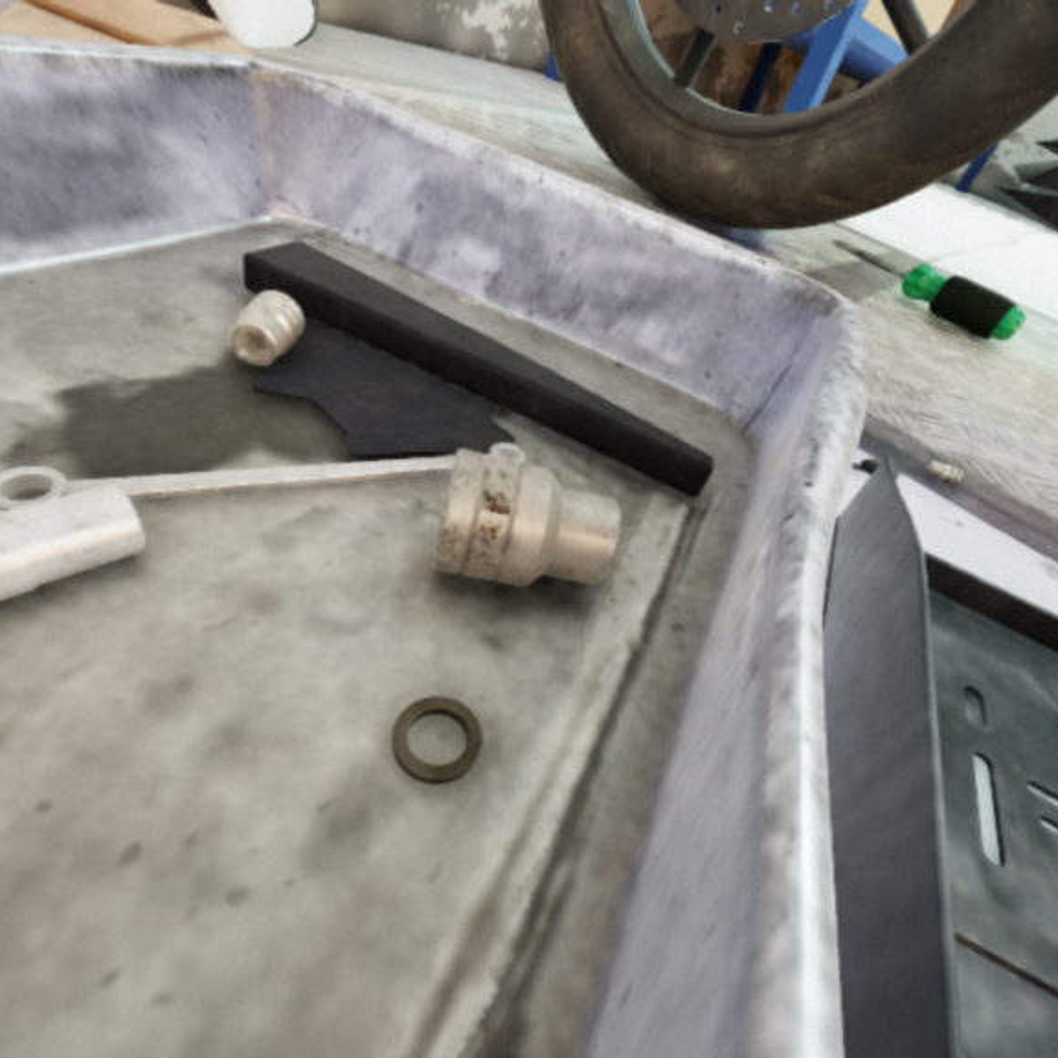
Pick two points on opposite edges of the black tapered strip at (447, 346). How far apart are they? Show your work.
Actual size ≈ 19.1 cm
Opposite edges: (246, 252), (712, 470)
Apparent size = √((712 - 246)² + (470 - 252)²) = 514 px
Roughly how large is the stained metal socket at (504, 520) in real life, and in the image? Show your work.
Actual size ≈ 4.2 cm
Opposite edges: (444, 508), (616, 544)
Apparent size = √((616 - 444)² + (544 - 508)²) = 176 px
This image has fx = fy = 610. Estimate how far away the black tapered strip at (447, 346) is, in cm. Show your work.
Distance from the camera = focal length × actual size / apparent size = 610 × 19.1 / 514 = 22.7 cm
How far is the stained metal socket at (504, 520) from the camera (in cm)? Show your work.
Distance from the camera = focal length × actual size / apparent size = 610 × 4.2 / 176 = 14.6 cm
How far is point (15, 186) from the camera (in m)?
0.20
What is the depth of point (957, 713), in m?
0.17
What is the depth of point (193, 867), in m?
0.10
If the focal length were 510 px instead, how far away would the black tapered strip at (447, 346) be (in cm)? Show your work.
Distance from the camera = focal length × actual size / apparent size = 510 × 19.1 / 514 = 19.0 cm
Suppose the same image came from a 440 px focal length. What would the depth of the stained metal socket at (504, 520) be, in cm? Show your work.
Distance from the camera = focal length × actual size / apparent size = 440 × 4.2 / 176 = 10.5 cm
